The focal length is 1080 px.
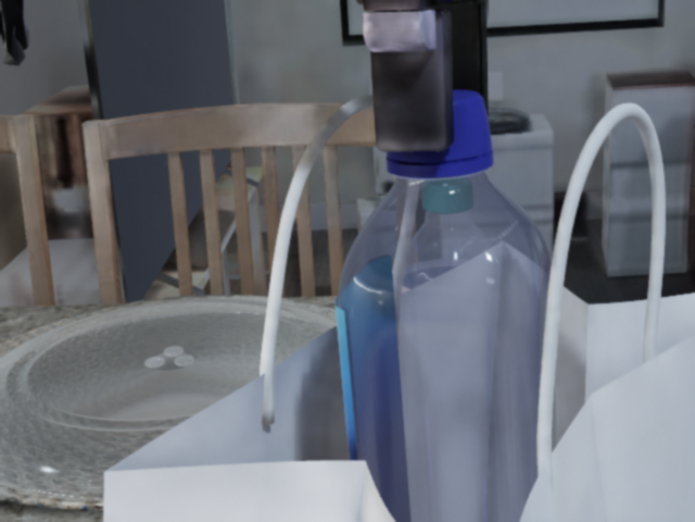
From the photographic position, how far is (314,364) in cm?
37.1

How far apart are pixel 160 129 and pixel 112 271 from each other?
0.704 feet

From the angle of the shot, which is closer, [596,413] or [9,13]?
[9,13]

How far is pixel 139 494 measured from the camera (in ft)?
0.940

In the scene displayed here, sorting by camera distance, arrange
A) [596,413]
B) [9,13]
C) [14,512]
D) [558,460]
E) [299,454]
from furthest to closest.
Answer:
[14,512], [299,454], [596,413], [558,460], [9,13]

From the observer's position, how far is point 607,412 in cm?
33.2

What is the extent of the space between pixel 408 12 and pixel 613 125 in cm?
6.5

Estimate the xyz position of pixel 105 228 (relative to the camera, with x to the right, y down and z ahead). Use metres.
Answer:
(-0.345, -0.046, 1.539)

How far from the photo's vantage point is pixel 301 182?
1.071 ft

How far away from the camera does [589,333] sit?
39.9cm

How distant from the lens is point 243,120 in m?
1.529

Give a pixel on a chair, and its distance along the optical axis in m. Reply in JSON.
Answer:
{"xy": [159, 128], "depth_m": 1.528}

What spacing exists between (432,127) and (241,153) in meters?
1.269

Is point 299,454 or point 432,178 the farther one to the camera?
point 299,454

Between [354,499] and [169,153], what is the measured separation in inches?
51.13

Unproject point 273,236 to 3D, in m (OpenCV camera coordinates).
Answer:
(-0.108, -0.036, 1.565)

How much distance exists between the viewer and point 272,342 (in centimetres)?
33.8

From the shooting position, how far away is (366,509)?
0.933ft
